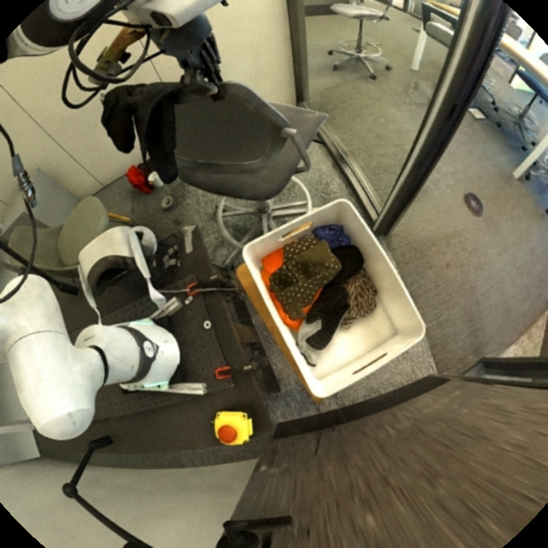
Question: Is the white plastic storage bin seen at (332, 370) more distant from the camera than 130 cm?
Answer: No

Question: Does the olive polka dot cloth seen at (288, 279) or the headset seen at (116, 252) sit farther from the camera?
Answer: The olive polka dot cloth

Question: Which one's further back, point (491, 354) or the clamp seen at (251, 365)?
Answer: Point (491, 354)

